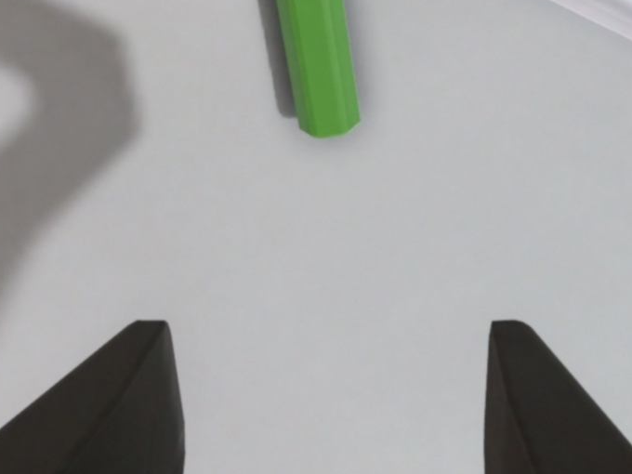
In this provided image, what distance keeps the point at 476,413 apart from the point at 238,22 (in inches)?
2.71

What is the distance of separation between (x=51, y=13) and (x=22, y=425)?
0.087 m

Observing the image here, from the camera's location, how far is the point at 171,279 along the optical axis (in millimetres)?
174

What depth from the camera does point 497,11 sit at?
0.155 meters

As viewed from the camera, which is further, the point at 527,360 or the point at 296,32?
the point at 296,32

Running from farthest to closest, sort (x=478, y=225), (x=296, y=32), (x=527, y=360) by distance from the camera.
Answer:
(x=478, y=225) → (x=296, y=32) → (x=527, y=360)

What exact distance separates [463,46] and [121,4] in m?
0.043

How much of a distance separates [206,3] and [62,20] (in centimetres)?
1.8

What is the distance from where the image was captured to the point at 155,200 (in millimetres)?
168

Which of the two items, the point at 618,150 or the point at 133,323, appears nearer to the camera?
the point at 133,323

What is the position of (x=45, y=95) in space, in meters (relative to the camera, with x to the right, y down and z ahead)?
(-0.034, -0.018, 0.161)

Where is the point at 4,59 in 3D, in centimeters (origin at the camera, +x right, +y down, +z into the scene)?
(-3.9, -2.2, 15.9)

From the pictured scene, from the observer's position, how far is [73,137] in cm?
16.4

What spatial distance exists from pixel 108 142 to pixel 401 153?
3.8cm

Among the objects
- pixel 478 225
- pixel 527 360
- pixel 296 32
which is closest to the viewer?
pixel 527 360

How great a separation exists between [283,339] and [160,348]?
0.265 feet

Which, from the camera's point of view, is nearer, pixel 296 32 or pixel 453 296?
pixel 296 32

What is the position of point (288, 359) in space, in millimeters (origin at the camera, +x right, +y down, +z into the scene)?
(-4, 18, 180)

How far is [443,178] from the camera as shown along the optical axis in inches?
6.53

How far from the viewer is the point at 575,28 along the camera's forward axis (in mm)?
155

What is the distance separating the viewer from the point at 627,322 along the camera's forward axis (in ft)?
0.578

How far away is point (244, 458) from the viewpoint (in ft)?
0.620

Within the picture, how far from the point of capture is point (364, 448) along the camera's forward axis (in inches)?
7.40
